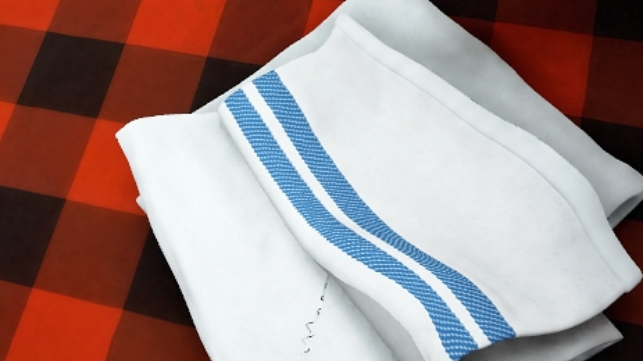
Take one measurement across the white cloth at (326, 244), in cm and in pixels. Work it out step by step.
Physical size ≈ 16.4 cm
Edges: (189, 310), (576, 125)
Apparent size = √((576 - 189)² + (310 - 125)²) = 429 px
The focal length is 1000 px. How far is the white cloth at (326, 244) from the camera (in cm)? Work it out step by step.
Distance from the camera = focal length · physical size / apparent size = 1000 · 16.4 / 429 = 38.2 cm
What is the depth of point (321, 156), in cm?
37.3
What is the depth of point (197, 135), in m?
0.383
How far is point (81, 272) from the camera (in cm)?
40.8
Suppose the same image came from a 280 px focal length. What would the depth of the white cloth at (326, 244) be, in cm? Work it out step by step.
Distance from the camera = focal length · physical size / apparent size = 280 · 16.4 / 429 = 10.7 cm
